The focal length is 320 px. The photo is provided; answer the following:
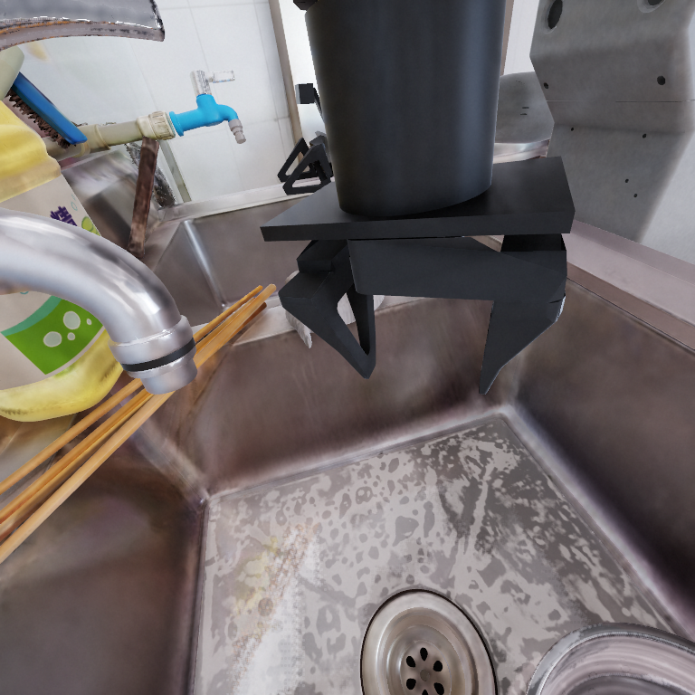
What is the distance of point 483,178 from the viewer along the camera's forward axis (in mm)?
105

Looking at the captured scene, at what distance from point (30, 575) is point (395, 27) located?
30.6 centimetres

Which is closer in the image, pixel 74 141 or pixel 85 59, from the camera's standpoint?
pixel 74 141

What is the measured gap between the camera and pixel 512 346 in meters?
0.12

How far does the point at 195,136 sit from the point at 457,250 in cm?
137.0

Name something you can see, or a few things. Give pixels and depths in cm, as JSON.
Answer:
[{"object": "wooden chopstick", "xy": [24, 495], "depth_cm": 19.4}, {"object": "blue brush", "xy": [47, 120], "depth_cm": 36.7}, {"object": "silver tap handle", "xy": [203, 87], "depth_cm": 46.1}]

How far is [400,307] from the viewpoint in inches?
12.69

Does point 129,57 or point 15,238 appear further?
point 129,57

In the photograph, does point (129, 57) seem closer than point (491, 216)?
No

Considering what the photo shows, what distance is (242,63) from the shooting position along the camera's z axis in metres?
1.09

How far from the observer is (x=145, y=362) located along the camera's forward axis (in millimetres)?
83

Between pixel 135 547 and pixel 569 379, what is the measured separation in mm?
445

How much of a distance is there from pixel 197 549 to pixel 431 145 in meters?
0.45

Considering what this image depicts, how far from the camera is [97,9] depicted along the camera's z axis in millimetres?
63

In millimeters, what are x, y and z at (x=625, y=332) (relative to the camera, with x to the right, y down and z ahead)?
(233, -13, 270)

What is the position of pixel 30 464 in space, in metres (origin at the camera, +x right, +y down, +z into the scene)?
(-0.209, 0.077, 0.213)

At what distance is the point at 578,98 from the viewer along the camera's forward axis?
38.9cm

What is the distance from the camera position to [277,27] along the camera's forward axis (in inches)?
41.51
